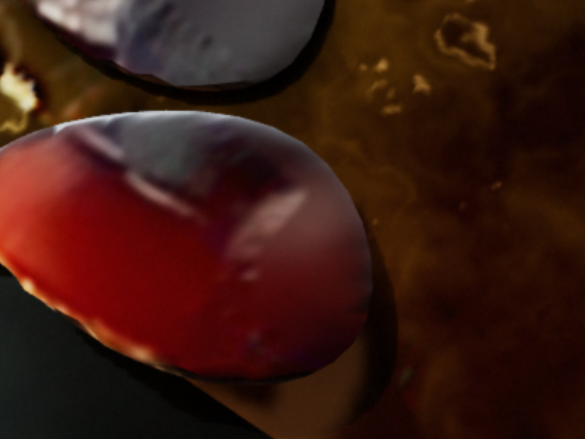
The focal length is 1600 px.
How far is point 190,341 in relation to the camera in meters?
0.565

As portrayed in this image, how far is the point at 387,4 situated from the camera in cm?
71.4

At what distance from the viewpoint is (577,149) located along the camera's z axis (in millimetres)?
686

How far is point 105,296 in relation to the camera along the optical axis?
0.571m

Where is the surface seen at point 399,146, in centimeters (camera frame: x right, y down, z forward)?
(4.5, -3.1, 68.6)

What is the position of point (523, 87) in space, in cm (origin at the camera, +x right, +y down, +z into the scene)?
(10.0, -5.7, 69.8)

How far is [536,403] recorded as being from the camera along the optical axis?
25.19 inches

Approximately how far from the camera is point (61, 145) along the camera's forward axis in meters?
0.627

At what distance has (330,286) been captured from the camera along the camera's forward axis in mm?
600

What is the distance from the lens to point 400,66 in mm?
701

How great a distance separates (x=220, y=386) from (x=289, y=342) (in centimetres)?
7.4

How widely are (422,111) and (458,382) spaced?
0.403 ft

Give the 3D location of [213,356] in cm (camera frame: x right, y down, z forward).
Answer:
(-2.8, 4.9, 56.4)

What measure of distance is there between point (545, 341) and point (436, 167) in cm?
8.8

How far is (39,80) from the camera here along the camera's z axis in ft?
2.285
